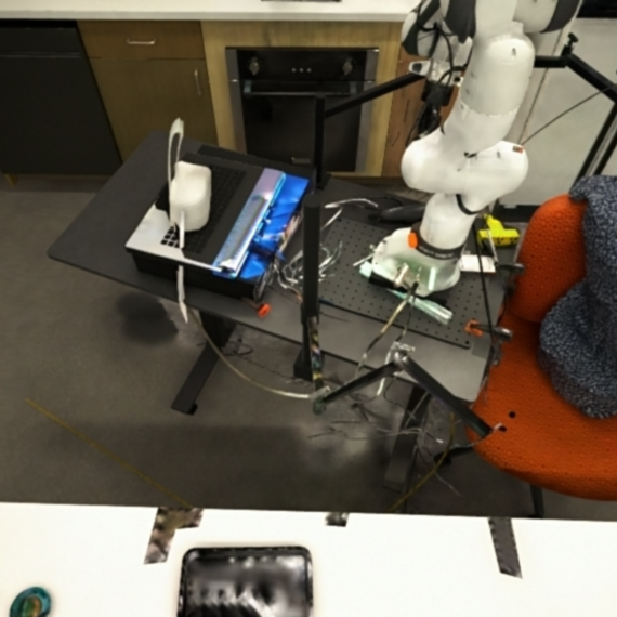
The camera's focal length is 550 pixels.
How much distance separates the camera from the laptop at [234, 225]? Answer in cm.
144 centimeters
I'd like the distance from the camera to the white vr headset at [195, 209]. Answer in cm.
138 centimeters
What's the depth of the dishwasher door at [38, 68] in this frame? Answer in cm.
224 centimeters
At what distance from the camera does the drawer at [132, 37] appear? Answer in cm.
216 centimeters
